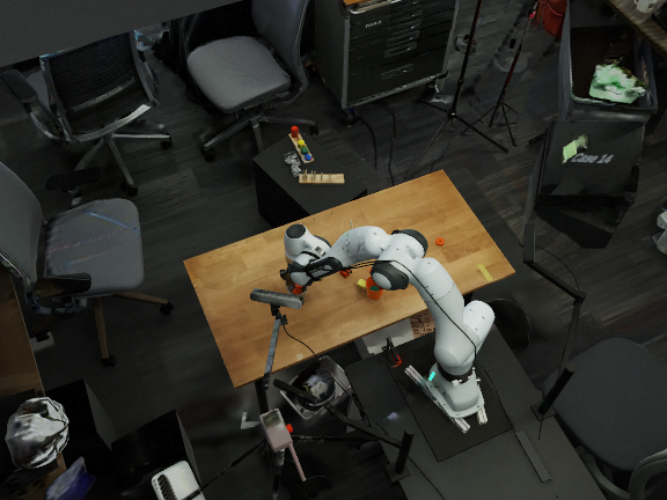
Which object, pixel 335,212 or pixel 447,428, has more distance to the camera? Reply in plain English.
Pixel 335,212 is further away.
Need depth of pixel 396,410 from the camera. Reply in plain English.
About 253 cm from the camera.
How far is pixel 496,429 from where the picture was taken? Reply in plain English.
Around 248 cm.
